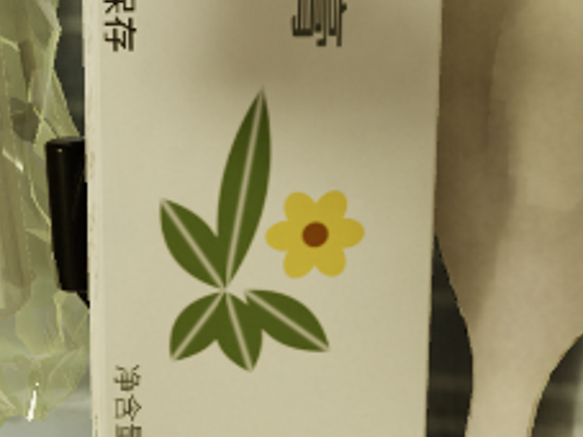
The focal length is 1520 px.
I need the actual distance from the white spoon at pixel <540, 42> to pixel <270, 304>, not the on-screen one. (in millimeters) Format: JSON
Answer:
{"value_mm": 47}
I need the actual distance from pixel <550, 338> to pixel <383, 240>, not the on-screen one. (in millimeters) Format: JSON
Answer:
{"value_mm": 28}
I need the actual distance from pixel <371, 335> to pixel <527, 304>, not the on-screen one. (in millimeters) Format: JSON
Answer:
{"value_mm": 25}
